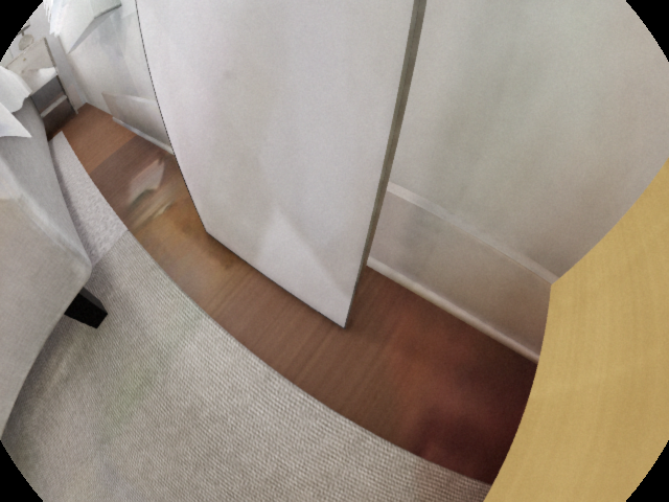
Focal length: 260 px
Give the depth of the spot at pixel 354,94 relative to the camera. I need it in millimetres. Spell it out.
one hundred thirty-eight millimetres
What is the depth value of the spot at pixel 282,413 (millimetres)? Spell it out.
three hundred twenty-two millimetres
How far into the scene is the spot at pixel 297,406, counting from the camera (millimetres)? Spell it out.
three hundred twenty-nine millimetres
